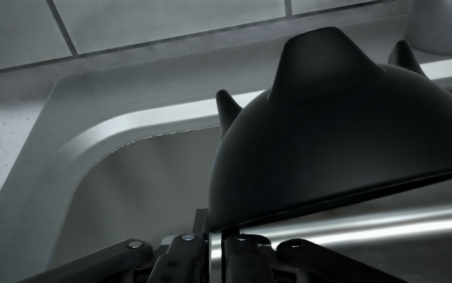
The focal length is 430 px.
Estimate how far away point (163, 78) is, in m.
0.345
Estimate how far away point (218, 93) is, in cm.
19.7
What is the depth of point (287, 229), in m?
0.358
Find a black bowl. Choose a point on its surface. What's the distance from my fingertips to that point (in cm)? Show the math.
Where the fingertips would meet: at (217, 229), depth ≈ 20.0 cm
Black bowl: at (378, 117), depth ≈ 14.0 cm
Forward = object depth - fingertip depth = 14.0 - 20.0 = -6.0 cm
Right of the fingertips ≈ 5.3 cm
Down from the fingertips ≈ -4.9 cm
Distance = √(forward² + right² + down²) = √((-6.0)² + 5.3² + (-4.9)²) = 9.4 cm
